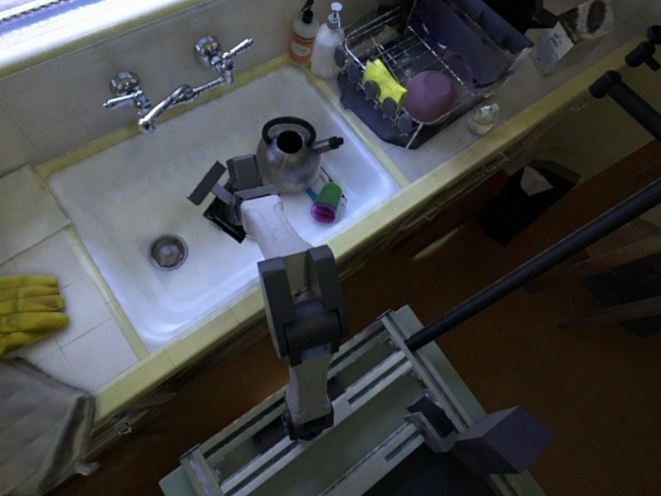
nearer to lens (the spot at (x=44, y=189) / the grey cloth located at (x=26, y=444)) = The grey cloth located at (x=26, y=444)
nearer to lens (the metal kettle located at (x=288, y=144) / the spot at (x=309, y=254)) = The spot at (x=309, y=254)
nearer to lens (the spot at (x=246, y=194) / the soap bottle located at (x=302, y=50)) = The spot at (x=246, y=194)
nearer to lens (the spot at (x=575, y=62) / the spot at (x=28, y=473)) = The spot at (x=28, y=473)
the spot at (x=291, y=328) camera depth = 467mm
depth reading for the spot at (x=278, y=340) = 461mm
